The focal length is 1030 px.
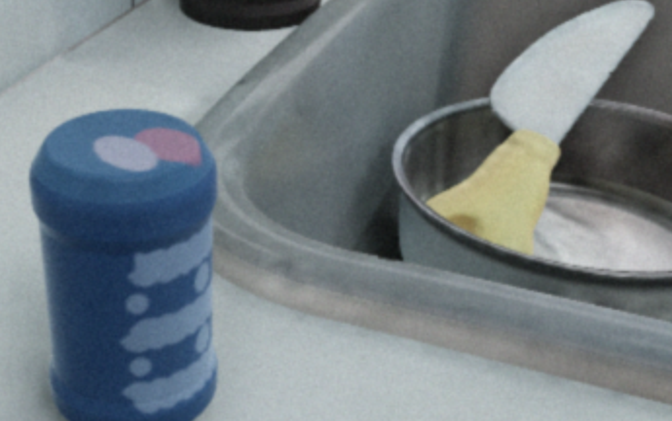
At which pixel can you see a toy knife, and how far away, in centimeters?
(550,100), 30.6 centimeters

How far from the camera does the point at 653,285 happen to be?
23.4 centimetres

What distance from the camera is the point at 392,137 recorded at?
301 millimetres

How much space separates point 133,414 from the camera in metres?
0.122

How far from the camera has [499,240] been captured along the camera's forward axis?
0.266m

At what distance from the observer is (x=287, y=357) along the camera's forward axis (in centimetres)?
14.3

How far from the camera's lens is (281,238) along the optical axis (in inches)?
6.27

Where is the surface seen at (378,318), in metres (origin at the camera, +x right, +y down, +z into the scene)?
(0.006, 0.015, 0.149)

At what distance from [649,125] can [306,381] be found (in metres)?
0.197

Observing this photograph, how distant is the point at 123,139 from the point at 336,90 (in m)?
0.129

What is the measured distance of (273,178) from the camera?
208 millimetres

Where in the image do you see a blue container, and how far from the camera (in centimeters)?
(137, 306), 11.5 centimeters

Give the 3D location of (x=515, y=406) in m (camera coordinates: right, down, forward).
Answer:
(0.023, 0.025, 0.138)

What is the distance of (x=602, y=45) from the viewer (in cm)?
32.3
